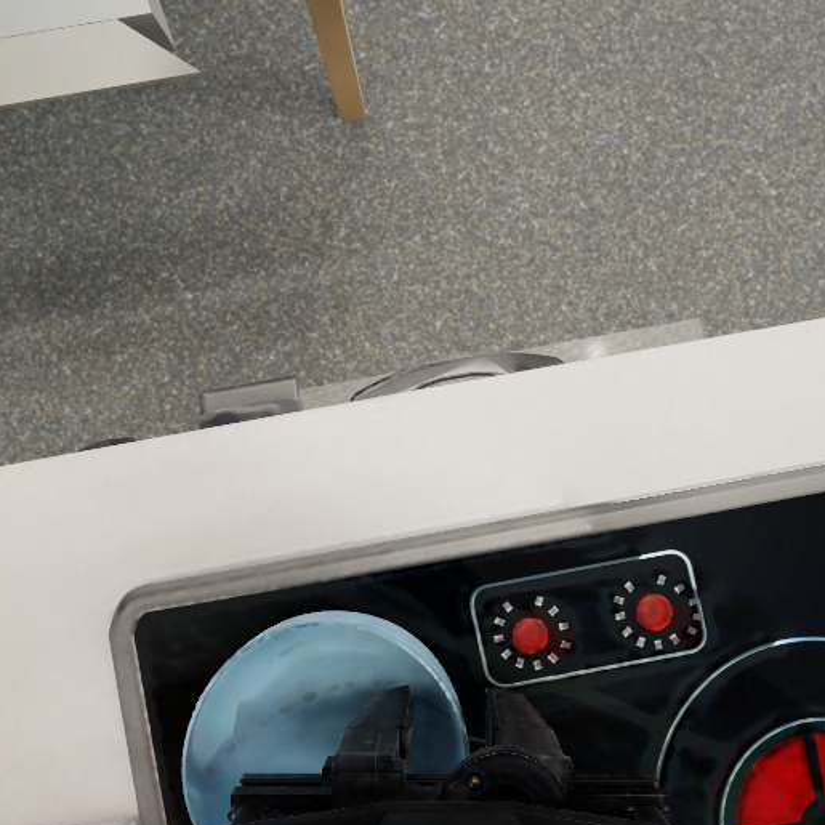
how far in front of the tool tip is the spot at pixel (151, 77), along the approach
=> ~0.9 centimeters
How far should you strafe to line up with the spot at pixel (151, 77)?
=> 9.2 centimeters left
how much further does the gripper need to advance to be level with the spot at pixel (21, 651)
=> ~1.7 centimeters
